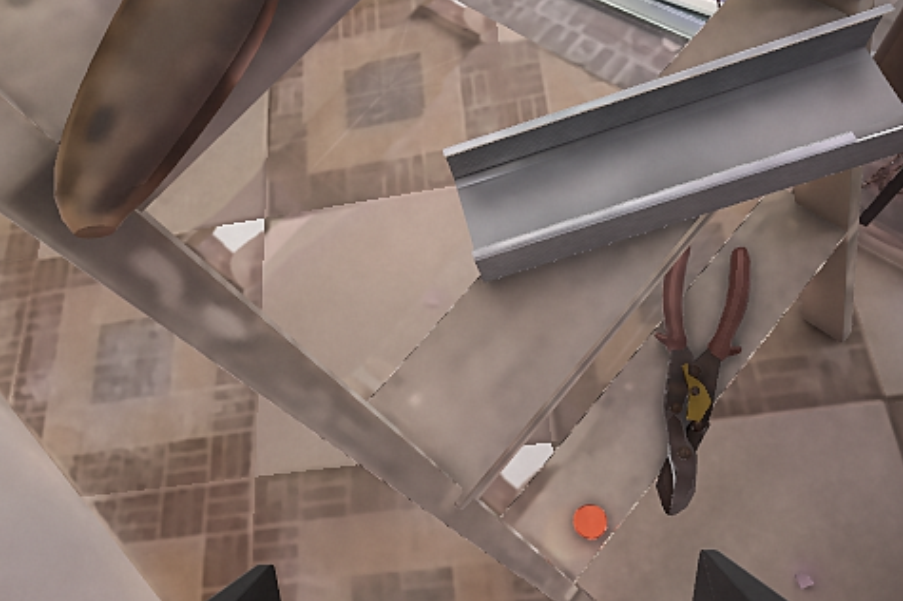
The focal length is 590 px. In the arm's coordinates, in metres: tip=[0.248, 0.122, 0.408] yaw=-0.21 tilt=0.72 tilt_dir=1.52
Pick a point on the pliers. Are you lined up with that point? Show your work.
Pliers: pixel (189, 25)
Where the gripper would land if lowered straight down: (564, 541)
Offset right in the image ≈ -0.057 m
Offset up in the image ≈ 0.109 m
Image right, in the arm's axes = (cos(yaw), sin(yaw)) = (cos(-0.21), sin(-0.21)) = (0.978, -0.208)
Image up, in the arm's axes = (-sin(yaw), cos(yaw)) = (0.208, 0.978)
Move = offset right · image right + offset up · image up = -0.057 · (0.978, -0.208) + 0.109 · (0.208, 0.978) = (-0.033, 0.118) m
Target = tip + move = (0.248, 0.122) + (-0.033, 0.118) = (0.215, 0.240) m
Length of the move = √((-0.033)² + 0.118²) = 0.123 m
Lined up (within 0.02 m)? 0.123 ≥ 0.02, so no
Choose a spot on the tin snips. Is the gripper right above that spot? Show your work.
Tin snips: pixel (696, 373)
Where the gripper would land if lowered straight down: (564, 541)
Offset right in the image ≈ 0.119 m
Offset up in the image ≈ 0.137 m
Image right, in the arm's axes = (cos(yaw), sin(yaw)) = (cos(-0.21), sin(-0.21)) = (0.978, -0.208)
Image up, in the arm's axes = (-sin(yaw), cos(yaw)) = (0.208, 0.978)
Move = offset right · image right + offset up · image up = 0.119 · (0.978, -0.208) + 0.137 · (0.208, 0.978) = (0.145, 0.109) m
Target = tip + move = (0.248, 0.122) + (0.145, 0.109) = (0.393, 0.231) m
Length of the move = √(0.145² + 0.109²) = 0.181 m
Lined up (within 0.02 m)? 0.181 ≥ 0.02, so no
